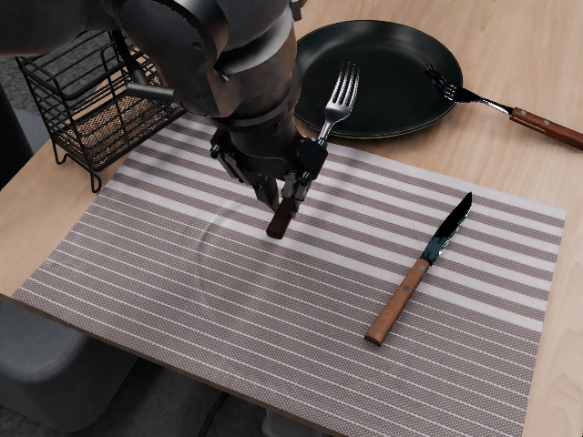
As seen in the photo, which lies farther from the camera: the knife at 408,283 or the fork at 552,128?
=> The fork.
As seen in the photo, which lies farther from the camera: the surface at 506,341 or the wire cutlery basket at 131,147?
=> The wire cutlery basket at 131,147.
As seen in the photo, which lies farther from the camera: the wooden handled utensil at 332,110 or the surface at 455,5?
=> The surface at 455,5.
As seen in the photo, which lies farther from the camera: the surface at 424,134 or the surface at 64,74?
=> The surface at 64,74.
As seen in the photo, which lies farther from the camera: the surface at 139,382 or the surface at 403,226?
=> The surface at 139,382.
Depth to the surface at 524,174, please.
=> 0.691m.
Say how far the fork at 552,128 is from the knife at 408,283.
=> 0.255m.
